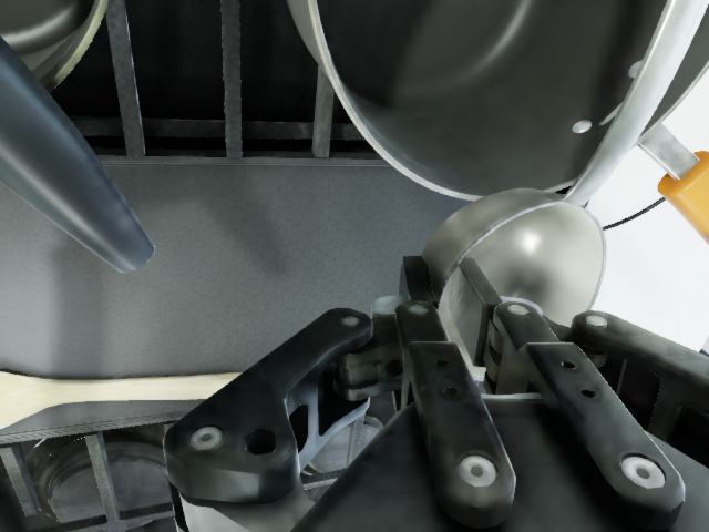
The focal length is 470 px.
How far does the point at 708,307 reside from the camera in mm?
600

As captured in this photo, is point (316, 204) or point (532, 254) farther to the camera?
point (316, 204)

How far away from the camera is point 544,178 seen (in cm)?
22.2

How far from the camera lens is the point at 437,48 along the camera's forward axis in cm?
29.6

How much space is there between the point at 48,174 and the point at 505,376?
15.3 centimetres

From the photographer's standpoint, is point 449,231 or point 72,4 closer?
point 449,231

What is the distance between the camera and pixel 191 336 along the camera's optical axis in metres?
0.366

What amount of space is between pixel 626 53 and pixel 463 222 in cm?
16.0

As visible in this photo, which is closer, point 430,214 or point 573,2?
point 573,2

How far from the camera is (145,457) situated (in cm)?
45.7

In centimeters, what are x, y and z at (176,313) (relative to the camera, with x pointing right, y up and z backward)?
(-13.3, -3.5, -35.2)

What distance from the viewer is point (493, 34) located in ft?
0.989

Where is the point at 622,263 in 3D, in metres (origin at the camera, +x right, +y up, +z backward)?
(0.289, 0.003, -0.507)

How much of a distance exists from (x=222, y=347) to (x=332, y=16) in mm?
254

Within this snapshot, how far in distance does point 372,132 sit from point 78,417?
1.130ft

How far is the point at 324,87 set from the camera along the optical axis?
29.3 centimetres

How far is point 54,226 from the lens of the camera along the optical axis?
0.295 metres
